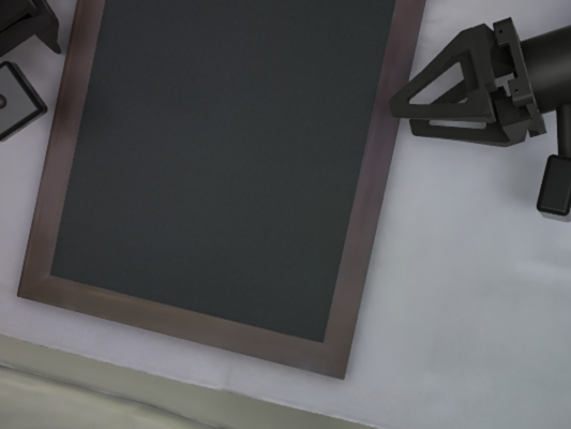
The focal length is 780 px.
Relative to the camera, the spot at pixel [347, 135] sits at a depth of 66.9 centimeters.
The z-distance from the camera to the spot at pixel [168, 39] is 67.5 centimeters.
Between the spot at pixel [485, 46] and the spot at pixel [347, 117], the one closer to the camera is the spot at pixel [485, 46].
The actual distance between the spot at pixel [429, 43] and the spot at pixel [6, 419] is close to 47.0 centimeters.
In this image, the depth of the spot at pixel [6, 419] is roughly 61.5 centimeters.
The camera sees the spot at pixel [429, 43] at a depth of 68.4 centimeters.
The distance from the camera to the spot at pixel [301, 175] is 66.8 centimeters.
